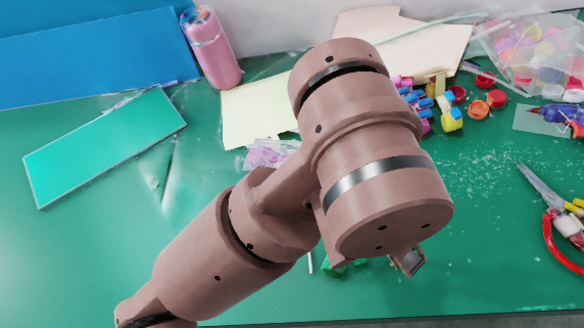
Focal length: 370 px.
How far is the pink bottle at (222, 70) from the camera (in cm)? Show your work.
Physical size ≈ 10.5 cm
Edge pixels: (209, 42), (231, 88)
Apparent size = sqrt((231 - 209)^2 + (88 - 42)^2) = 51 px
Depth = focal length * physical size / apparent size = 370 * 10.5 / 51 = 76.2 cm
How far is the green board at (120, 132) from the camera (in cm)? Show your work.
Physical size ≈ 32.0 cm
Edge pixels: (30, 185), (172, 103)
Apparent size = sqrt((172 - 30)^2 + (185 - 103)^2) = 164 px
Depth = focal length * physical size / apparent size = 370 * 32.0 / 164 = 72.2 cm
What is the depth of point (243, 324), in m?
0.533
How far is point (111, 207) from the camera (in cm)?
67.8
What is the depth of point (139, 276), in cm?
59.9
